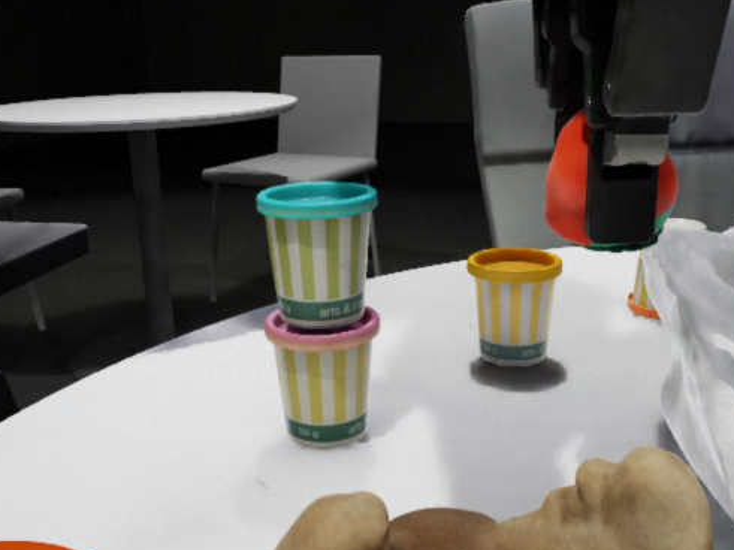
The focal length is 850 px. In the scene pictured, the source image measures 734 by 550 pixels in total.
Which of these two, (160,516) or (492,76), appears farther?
(492,76)

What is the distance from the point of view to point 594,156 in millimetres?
269

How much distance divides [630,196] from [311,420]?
0.562 ft

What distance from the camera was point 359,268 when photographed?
35.9 centimetres

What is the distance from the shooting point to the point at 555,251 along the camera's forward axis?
689 mm

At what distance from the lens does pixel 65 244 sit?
22.78 inches

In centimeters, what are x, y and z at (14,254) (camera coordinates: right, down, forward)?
(-22.2, -1.3, 53.6)

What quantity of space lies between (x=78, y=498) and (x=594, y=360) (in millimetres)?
274

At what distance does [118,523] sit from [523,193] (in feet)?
3.98

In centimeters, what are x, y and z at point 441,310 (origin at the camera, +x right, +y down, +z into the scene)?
(4.9, 2.3, 55.6)

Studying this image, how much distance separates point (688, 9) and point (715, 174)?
1.40 metres

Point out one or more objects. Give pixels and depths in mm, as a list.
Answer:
- teal-lidded modeling clay tub [335, 280]: 352 mm
- orange lid tub [507, 326]: 450 mm
- pink-lidded modeling clay tub [305, 381]: 363 mm

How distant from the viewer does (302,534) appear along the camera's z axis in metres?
0.16

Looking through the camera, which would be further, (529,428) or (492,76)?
(492,76)

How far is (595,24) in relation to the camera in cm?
25.7

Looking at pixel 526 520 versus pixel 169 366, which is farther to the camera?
pixel 169 366

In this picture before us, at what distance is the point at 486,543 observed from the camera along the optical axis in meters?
0.22

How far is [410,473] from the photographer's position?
13.96 inches
